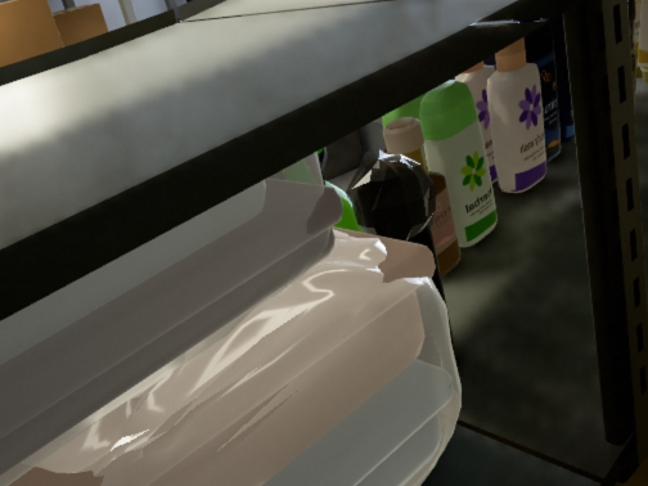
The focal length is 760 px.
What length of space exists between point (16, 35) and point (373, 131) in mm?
1223

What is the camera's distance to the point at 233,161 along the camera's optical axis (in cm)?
24.6

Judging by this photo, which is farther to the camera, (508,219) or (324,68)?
(508,219)

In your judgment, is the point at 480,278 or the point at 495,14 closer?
the point at 495,14

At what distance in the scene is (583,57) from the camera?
0.355 metres

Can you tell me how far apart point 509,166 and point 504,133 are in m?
0.036

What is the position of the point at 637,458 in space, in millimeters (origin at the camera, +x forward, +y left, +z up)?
(462, -190, -131)

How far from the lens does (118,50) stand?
1.559ft

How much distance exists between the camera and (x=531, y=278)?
62.7cm

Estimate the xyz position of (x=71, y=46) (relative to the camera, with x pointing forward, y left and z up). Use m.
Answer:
(0.479, 0.159, 0.123)

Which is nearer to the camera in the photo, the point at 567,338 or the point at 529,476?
the point at 529,476

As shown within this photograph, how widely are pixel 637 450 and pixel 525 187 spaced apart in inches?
14.17

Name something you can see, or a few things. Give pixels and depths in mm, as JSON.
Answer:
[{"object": "body wash bottle", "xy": [514, 89], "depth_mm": 720}]

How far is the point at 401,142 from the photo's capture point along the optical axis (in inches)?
24.15

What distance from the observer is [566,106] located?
84.1cm

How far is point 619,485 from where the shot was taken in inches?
32.28

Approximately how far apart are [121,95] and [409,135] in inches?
13.02

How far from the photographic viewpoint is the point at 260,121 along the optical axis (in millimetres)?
223
